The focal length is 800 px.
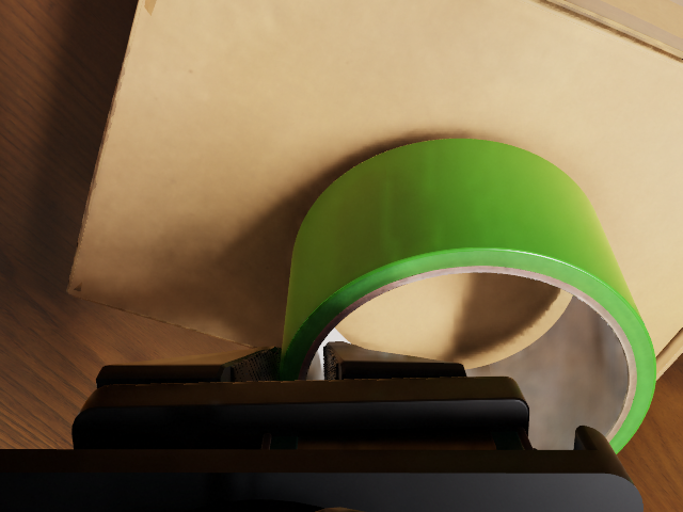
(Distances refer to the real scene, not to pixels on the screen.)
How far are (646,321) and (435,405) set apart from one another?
15.7 cm

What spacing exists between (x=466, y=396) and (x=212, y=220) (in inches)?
4.95

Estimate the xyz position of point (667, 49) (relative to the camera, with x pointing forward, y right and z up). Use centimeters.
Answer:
(20.0, 8.1, 5.1)

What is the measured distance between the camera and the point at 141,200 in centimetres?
22.7

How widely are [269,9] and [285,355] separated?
0.273 feet

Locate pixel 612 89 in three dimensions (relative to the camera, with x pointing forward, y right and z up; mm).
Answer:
(207, 70, 43)

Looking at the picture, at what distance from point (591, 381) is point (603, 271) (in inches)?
1.88

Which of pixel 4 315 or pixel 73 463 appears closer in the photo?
pixel 73 463

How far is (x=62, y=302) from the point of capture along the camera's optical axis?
0.38m

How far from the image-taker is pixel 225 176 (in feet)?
0.73

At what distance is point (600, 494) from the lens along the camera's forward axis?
0.11 m

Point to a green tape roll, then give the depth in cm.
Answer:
[538, 208], 18.2 cm

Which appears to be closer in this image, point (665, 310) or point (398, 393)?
point (398, 393)

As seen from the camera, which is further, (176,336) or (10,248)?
(176,336)

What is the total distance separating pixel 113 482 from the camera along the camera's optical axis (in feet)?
0.35

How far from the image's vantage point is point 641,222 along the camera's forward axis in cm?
23.2

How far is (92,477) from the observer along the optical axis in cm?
10.6

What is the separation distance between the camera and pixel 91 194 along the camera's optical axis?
22.6cm
